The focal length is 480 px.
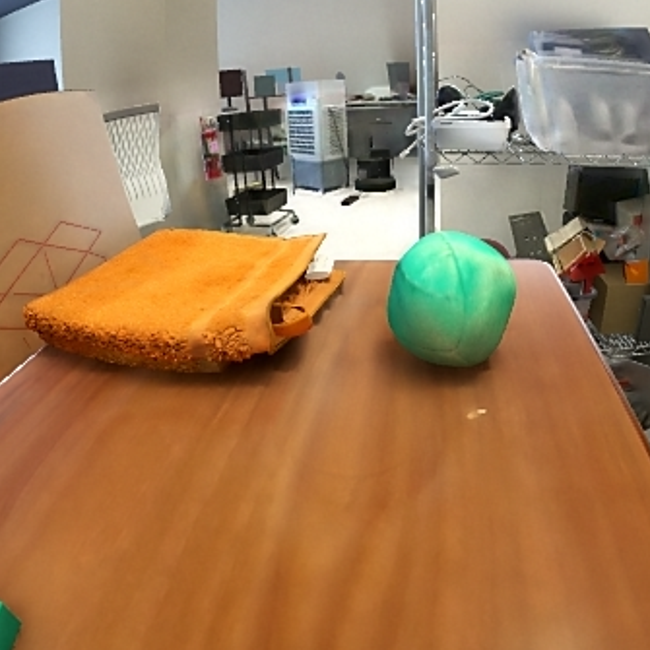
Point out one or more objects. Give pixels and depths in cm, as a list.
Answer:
- orange folded cloth [193, 328]: 23.4 cm
- green ball [455, 303]: 20.5 cm
- green block [0, 610]: 11.3 cm

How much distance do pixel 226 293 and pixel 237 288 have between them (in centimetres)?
1.2

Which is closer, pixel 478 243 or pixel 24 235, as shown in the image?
pixel 478 243

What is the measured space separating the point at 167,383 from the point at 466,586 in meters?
0.179

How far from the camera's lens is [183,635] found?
0.409ft

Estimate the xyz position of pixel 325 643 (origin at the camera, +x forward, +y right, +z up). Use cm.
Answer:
(12.1, -0.4, -9.4)

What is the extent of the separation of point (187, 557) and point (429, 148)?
1064mm

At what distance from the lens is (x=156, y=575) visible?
0.145 m

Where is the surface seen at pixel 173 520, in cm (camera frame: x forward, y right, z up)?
(16.7, -5.8, -7.5)

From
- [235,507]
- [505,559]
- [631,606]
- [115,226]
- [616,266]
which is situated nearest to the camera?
[631,606]

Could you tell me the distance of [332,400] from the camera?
0.743ft

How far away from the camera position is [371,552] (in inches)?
5.89

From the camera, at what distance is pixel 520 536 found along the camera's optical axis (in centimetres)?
14.4

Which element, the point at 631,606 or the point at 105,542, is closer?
the point at 631,606

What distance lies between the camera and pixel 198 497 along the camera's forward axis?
17.7 centimetres

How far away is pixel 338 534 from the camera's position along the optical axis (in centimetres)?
15.8

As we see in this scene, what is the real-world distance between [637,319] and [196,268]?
136.1 cm

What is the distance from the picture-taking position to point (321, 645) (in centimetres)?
12.1
